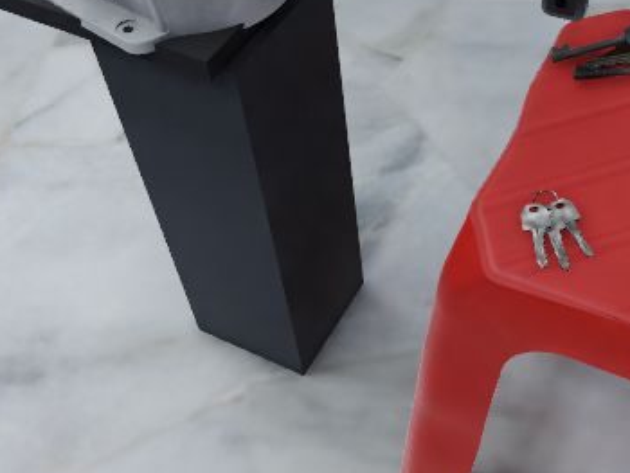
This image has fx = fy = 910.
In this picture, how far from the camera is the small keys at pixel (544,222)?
54.6 centimeters
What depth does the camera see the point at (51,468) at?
98.3 centimeters
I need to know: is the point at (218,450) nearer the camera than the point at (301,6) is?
No
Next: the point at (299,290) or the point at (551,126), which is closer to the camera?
The point at (551,126)
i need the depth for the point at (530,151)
59.0 centimeters
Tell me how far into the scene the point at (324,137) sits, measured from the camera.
84.7 centimeters
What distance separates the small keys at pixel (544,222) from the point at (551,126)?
8.9 centimeters
